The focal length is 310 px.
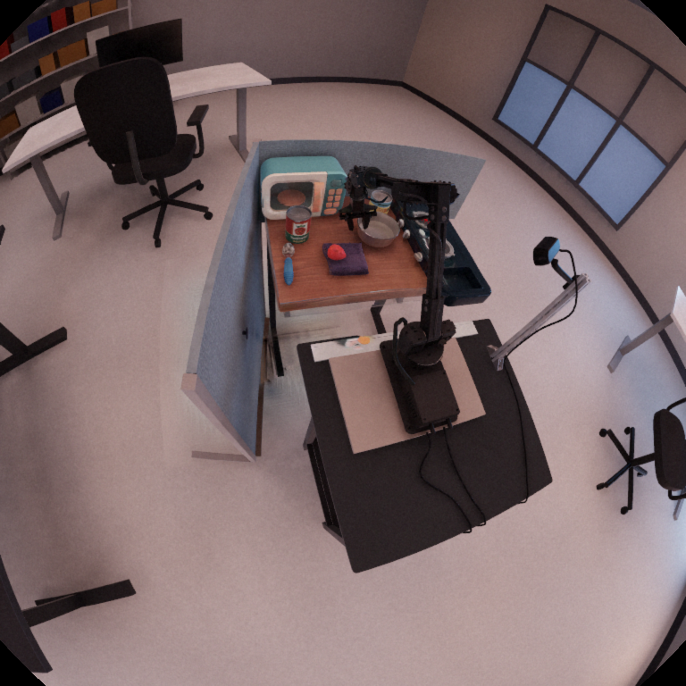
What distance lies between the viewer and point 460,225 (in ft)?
7.068

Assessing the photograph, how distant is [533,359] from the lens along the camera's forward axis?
167.9cm

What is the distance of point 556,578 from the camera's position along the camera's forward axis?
105.6cm

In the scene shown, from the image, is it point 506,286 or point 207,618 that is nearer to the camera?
point 207,618

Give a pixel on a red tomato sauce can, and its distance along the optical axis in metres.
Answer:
(303, 213), 0.748 metres

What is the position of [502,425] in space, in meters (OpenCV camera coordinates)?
(0.376, 0.195, 0.655)

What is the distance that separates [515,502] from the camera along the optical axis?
1.868ft

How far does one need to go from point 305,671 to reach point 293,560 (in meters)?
0.548

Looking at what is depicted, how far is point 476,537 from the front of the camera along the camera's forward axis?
1150 millimetres

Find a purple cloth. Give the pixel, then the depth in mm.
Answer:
(356, 259), 776 mm

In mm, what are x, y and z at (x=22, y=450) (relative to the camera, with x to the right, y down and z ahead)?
(-1602, 539, 903)

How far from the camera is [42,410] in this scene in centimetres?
102.7

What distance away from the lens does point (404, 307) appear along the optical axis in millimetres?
1670

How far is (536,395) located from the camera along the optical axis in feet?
5.124

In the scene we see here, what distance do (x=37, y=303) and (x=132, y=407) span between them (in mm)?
1095

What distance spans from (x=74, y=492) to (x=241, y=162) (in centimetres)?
245.2

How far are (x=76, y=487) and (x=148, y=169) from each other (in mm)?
1589

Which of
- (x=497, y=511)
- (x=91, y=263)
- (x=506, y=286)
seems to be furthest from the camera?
(x=506, y=286)

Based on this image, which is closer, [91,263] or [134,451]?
[134,451]
